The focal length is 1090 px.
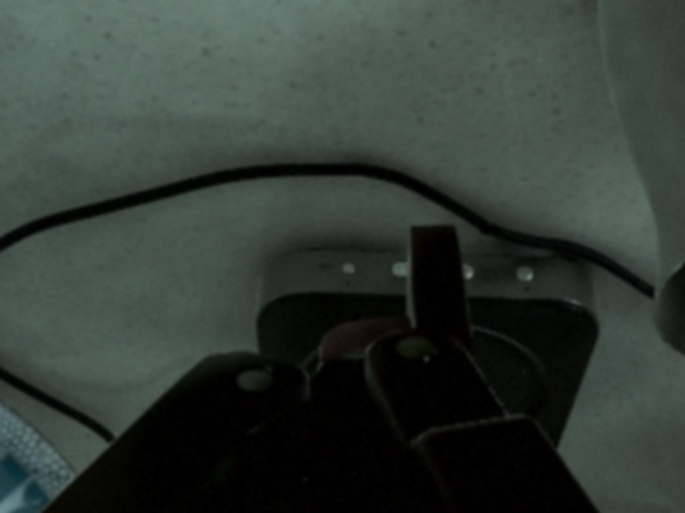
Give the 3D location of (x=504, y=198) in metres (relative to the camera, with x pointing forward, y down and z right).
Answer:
(0.518, -0.028, 0.078)

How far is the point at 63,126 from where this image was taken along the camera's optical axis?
1.608 feet

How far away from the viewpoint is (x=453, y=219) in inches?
20.92

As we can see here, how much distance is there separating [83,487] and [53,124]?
1.344 feet

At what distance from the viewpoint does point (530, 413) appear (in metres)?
0.61

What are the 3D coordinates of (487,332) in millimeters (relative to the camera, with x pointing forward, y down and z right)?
(544, 38, 74)

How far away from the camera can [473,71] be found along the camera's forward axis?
455mm

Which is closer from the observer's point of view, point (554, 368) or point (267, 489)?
point (267, 489)

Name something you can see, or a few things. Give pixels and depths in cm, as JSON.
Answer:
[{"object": "black power cord", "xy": [31, 390], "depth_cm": 65.5}]

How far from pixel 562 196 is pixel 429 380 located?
412 mm

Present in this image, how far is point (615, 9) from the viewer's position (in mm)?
371

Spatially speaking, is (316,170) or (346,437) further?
(316,170)

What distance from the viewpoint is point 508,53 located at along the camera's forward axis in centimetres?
44.7

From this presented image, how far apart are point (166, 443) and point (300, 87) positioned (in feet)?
1.22

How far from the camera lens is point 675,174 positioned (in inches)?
12.64

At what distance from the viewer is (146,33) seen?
1.464 feet

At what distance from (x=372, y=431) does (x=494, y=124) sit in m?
0.37
